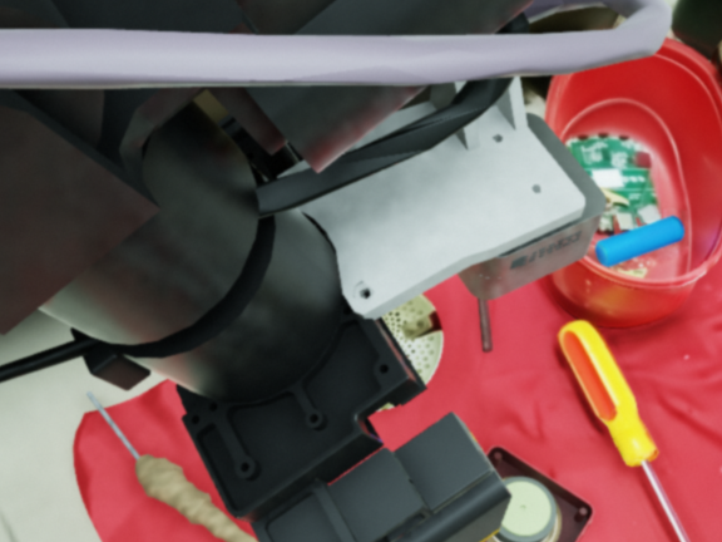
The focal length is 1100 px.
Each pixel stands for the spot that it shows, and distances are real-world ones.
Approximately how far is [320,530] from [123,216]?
0.14 meters

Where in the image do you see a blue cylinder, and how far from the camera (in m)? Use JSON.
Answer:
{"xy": [622, 250], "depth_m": 0.688}

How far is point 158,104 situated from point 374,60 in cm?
7.5

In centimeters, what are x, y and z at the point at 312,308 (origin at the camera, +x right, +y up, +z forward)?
(-1.2, -0.9, 28.0)

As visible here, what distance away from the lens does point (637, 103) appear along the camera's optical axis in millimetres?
765

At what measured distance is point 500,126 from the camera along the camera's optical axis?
1.016ft

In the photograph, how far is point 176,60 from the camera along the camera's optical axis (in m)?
0.12

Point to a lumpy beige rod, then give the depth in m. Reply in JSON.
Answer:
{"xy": [174, 493], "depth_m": 0.605}

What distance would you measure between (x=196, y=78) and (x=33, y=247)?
6.6 centimetres

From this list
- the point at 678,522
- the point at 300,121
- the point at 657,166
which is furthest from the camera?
the point at 657,166

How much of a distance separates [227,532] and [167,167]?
1.388ft

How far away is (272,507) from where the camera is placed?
29.1 cm

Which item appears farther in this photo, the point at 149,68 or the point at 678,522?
the point at 678,522

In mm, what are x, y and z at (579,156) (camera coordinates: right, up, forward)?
(147, 77, 739)

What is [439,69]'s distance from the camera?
12.7 centimetres

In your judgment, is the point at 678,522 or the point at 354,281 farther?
the point at 678,522

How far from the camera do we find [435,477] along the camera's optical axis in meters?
0.30

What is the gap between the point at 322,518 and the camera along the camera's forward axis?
0.30 meters

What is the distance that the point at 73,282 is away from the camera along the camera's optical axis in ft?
0.70
